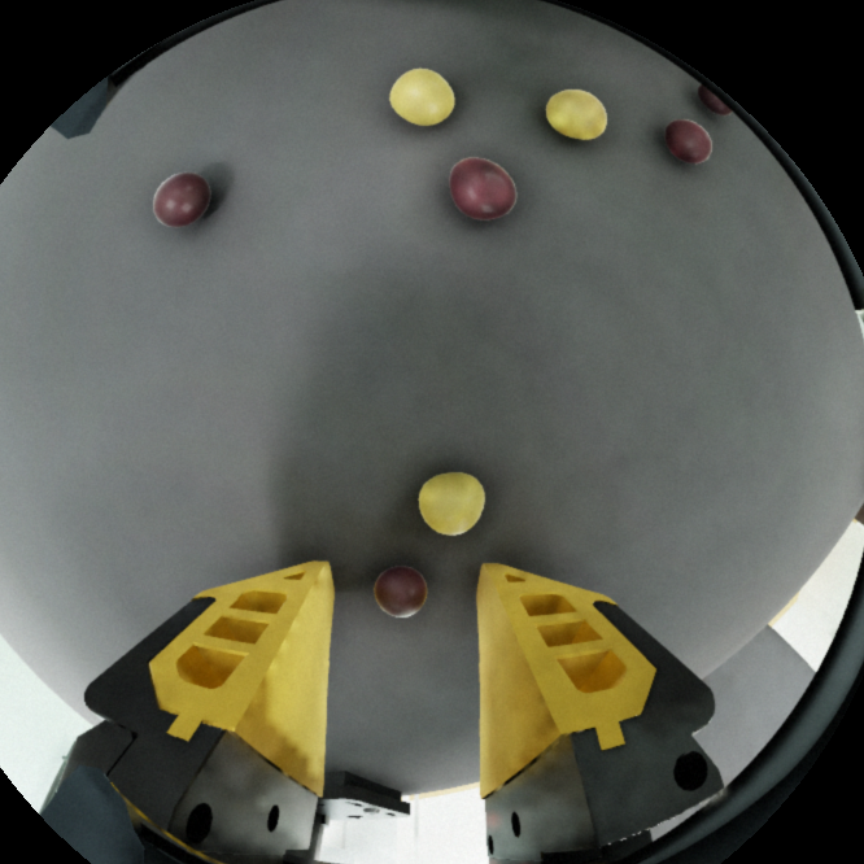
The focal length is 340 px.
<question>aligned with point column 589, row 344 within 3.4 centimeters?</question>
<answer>no</answer>
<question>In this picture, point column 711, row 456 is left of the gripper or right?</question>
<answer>right</answer>
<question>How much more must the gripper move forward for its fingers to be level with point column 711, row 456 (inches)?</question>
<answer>0.3</answer>
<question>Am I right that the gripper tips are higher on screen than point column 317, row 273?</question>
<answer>no</answer>
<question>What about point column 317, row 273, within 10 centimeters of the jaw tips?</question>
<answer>yes</answer>
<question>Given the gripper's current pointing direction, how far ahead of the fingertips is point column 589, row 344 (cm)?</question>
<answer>1.0</answer>
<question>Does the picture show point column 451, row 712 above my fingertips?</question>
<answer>no</answer>
